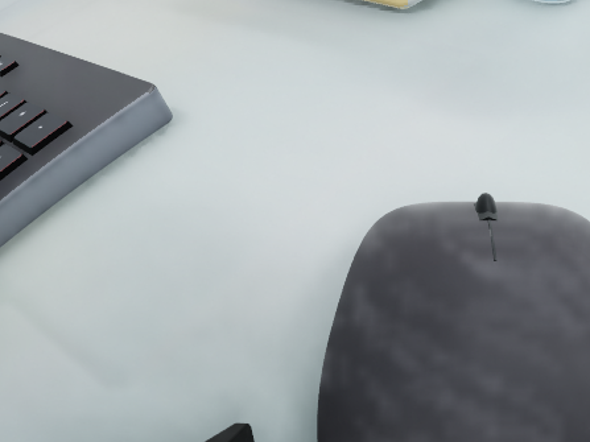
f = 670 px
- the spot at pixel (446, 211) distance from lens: 0.152 meters.
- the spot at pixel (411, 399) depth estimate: 0.101 meters.
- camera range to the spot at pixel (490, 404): 0.096 meters.
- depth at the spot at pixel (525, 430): 0.092 meters.
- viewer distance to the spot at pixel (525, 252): 0.124 meters.
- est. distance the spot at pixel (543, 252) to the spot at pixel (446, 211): 0.033 meters.
